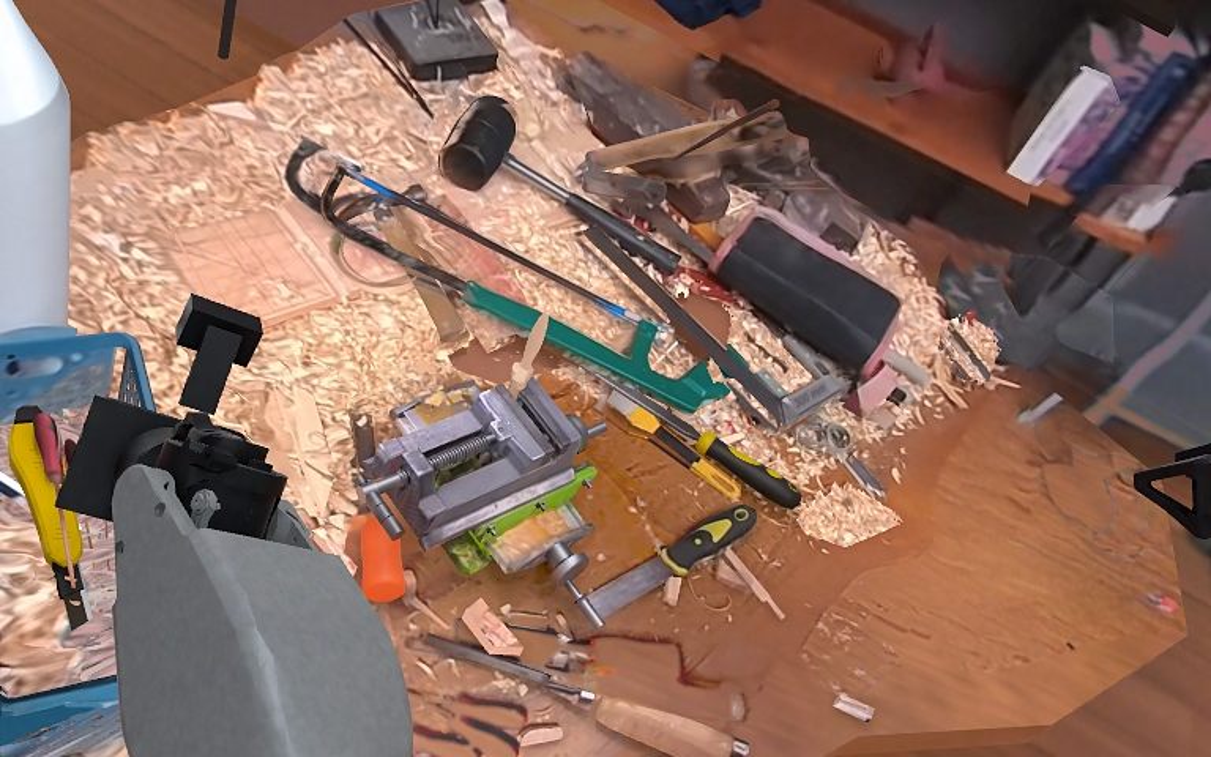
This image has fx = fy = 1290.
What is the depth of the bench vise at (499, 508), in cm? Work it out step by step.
Physical span ≈ 16.2 cm
Edge pixels: (469, 575), (550, 397)
Apparent span = sqrt((550 - 469)^2 + (575 - 397)^2) = 196 px
Distance from the camera = focal length * physical span / apparent span = 1290 * 16.2 / 196 = 106.6 cm
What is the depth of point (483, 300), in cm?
122.0
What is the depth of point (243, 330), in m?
0.741
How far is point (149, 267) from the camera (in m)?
1.153
